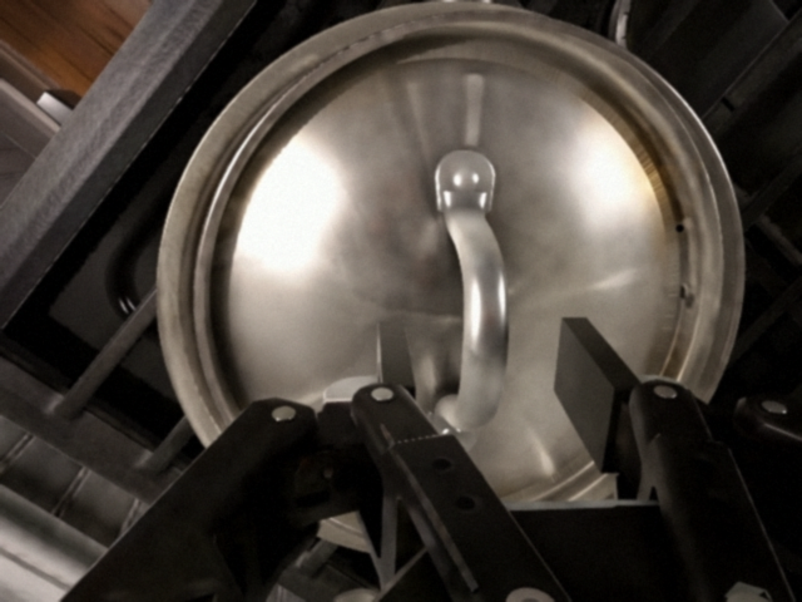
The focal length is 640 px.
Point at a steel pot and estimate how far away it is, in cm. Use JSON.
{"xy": [677, 100], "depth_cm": 20.9}
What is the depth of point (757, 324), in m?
0.351
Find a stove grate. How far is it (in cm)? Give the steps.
Position in the image: (114, 128)
Edge pixels: (67, 119), (128, 166)
Apparent size = sqrt((128 - 67)^2 + (166 - 119)^2) = 77 px
Actual size ≈ 3.4 cm
Distance = focal length * actual size / apparent size = 640 * 3.4 / 77 = 28.3 cm
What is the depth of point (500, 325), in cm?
17.1
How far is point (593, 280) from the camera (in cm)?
22.1
